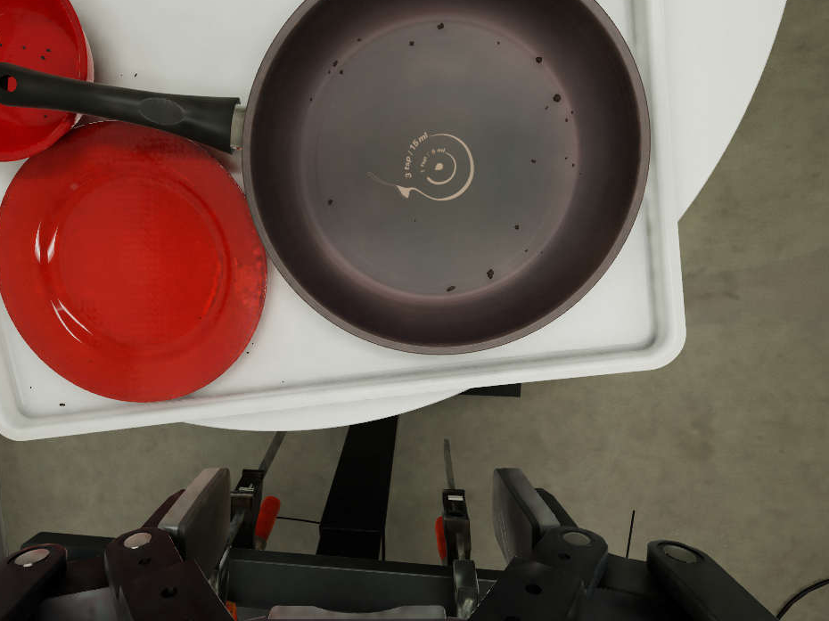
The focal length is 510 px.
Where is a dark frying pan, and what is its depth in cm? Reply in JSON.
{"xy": [422, 172], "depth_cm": 44.9}
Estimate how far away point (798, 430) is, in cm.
117.3
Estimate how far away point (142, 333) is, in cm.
49.6
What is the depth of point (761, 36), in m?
0.415
